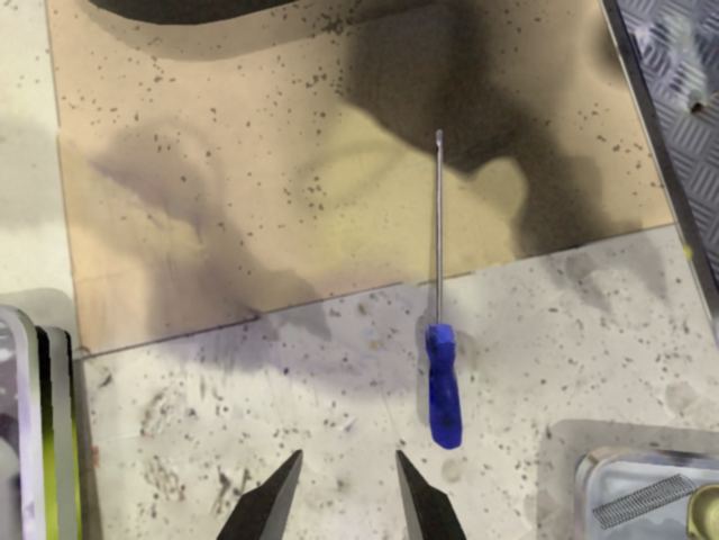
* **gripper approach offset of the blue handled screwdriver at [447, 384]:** 75 mm.
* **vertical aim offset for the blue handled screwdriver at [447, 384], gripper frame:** Up 6 mm.
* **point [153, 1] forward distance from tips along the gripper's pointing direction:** 25 mm.
